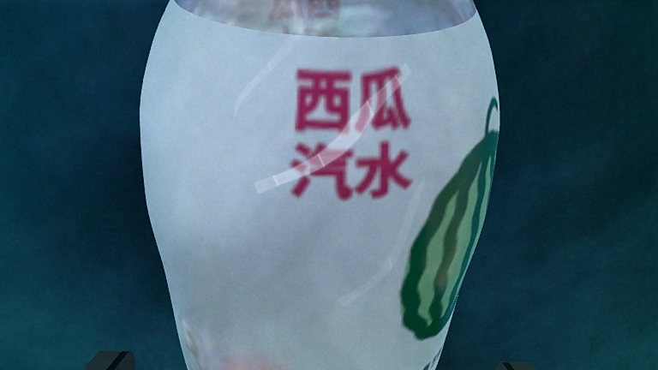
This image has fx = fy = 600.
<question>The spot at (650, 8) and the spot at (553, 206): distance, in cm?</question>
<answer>5.9 centimeters.</answer>
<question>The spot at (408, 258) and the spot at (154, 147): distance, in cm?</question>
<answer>4.4 centimeters.</answer>
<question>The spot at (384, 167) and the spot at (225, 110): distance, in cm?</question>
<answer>2.4 centimeters.</answer>
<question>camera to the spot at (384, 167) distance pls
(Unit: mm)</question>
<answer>85 millimeters.</answer>
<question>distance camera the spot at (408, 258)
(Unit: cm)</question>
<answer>9.4 centimeters.</answer>
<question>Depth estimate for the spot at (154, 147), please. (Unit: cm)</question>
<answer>9.7 centimeters.</answer>
